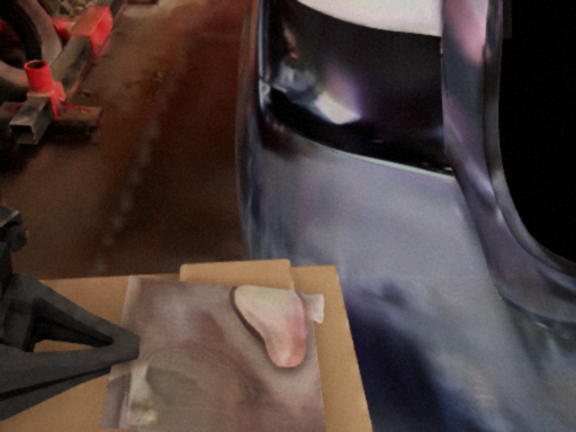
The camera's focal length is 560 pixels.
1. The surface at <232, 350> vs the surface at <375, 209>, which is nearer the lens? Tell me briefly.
The surface at <232, 350> sits closer.
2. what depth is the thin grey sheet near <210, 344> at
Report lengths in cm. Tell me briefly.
Around 33.3 cm.
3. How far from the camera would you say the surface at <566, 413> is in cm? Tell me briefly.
69.5 cm.
